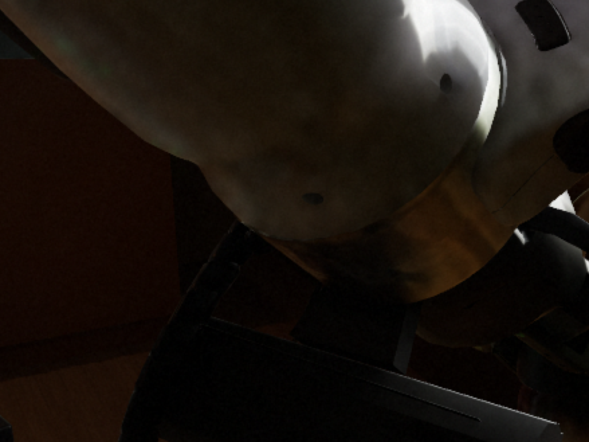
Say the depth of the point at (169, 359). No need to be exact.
32 cm

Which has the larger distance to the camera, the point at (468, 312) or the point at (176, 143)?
the point at (468, 312)

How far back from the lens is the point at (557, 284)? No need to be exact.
35 cm

